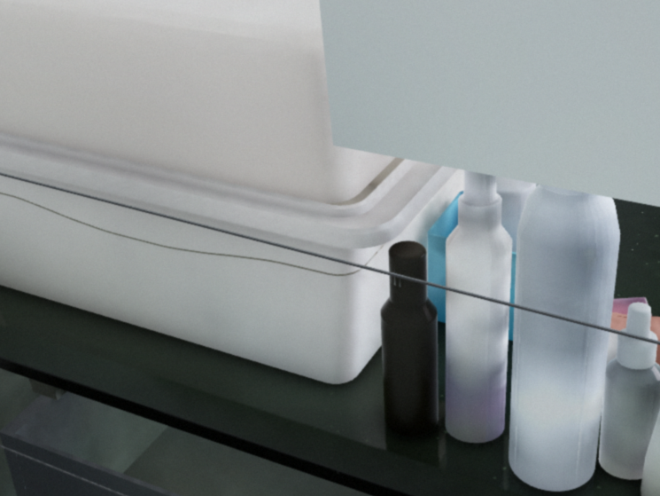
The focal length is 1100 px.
> From where this photo was taken, how far away is the slim bottle seen at 469,401? (in metres)
0.677 metres
> How far is the tall whitish bottle seen at 562,384 away from the surface at 296,448? (in metres)
0.184 metres
> please estimate depth for the tall whitish bottle seen at 562,384
(in metres)
0.610 metres
> Depth-wise, the dark bottle seen at 415,387 or the surface at 64,258: which comes first?
The dark bottle seen at 415,387
> From where this photo was taken, how far away is the surface at 463,389? (in metres)
0.673 metres
> between the surface at 489,189 and the surface at 296,448 which is further from camera
The surface at 296,448
